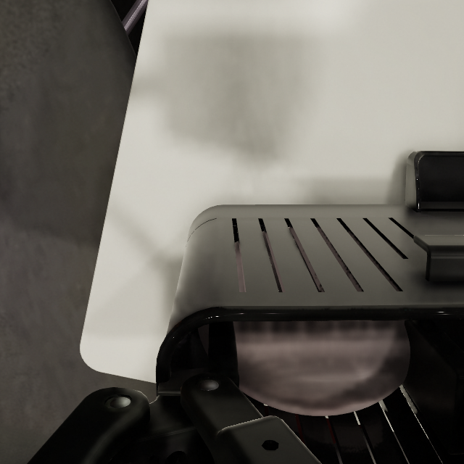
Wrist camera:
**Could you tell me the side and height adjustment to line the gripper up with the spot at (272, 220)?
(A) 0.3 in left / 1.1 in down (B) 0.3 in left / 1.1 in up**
B

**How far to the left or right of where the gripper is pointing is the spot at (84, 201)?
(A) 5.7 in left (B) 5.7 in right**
A

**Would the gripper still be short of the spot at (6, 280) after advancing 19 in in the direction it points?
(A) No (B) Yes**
A

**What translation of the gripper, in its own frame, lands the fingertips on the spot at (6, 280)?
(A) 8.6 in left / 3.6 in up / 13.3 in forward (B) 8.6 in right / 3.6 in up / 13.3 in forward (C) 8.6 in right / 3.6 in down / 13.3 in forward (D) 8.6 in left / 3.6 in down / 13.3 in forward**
D

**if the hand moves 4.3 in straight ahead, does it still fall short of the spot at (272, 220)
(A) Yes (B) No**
B

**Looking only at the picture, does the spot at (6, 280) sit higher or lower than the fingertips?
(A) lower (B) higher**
B

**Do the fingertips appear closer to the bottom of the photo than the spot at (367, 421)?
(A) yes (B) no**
B

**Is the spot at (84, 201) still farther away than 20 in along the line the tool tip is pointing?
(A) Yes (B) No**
B

